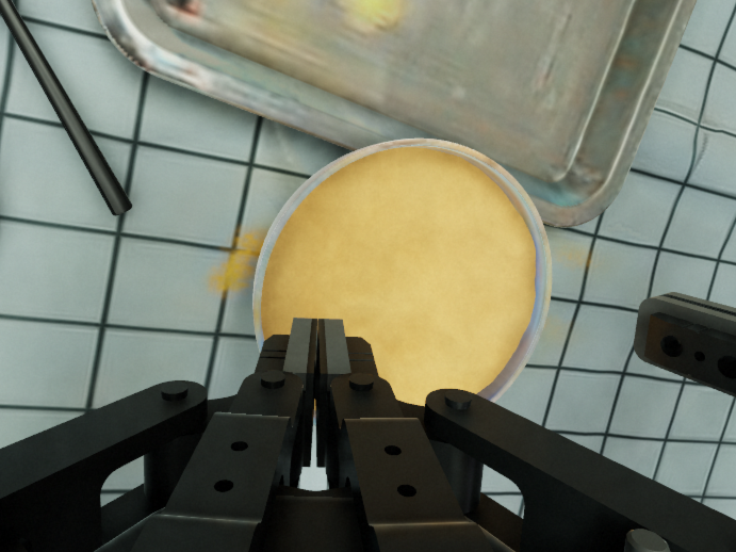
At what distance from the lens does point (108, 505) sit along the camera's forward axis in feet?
0.342

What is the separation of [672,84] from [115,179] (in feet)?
0.930

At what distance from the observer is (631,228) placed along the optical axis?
0.316 meters

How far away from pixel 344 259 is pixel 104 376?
0.114m

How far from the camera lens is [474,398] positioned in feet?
0.370

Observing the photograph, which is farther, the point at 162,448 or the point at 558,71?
the point at 558,71

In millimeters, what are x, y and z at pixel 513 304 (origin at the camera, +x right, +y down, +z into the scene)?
(58, 11, 234)

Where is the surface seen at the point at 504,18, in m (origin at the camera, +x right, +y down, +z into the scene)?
(0.062, -0.118, 0.254)

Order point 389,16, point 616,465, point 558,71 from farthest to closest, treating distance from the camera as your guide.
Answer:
1. point 558,71
2. point 389,16
3. point 616,465

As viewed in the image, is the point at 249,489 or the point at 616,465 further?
the point at 616,465

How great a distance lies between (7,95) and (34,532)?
0.174 meters

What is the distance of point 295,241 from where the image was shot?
0.196 m

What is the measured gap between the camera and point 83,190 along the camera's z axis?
0.691ft

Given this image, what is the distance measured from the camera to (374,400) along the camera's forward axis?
0.109 m

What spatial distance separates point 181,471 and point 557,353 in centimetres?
25.7

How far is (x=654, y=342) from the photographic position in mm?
185

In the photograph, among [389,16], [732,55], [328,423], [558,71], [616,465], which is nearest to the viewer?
[616,465]

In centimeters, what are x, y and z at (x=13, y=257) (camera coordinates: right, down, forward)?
(-13.8, -0.7, 20.9)

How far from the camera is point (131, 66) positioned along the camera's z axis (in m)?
0.207

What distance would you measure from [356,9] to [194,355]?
164mm

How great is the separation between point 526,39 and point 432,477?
0.237m

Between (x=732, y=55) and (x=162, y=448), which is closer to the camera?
(x=162, y=448)

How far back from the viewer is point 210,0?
0.207m
